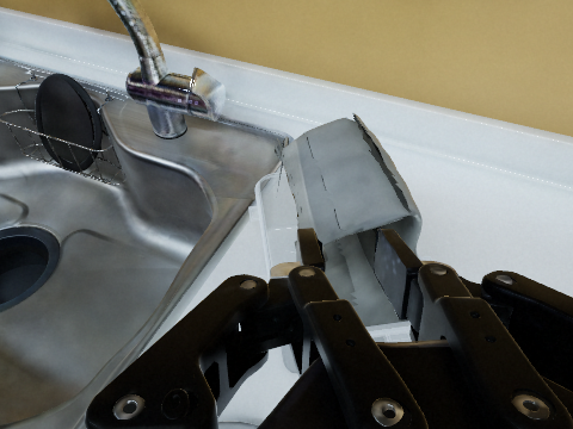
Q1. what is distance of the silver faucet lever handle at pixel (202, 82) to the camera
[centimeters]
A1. 43 cm

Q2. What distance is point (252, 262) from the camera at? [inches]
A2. 15 in

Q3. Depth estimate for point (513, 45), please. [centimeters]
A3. 42 cm

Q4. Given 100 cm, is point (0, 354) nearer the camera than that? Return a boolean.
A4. true

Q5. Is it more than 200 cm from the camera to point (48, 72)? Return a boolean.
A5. false

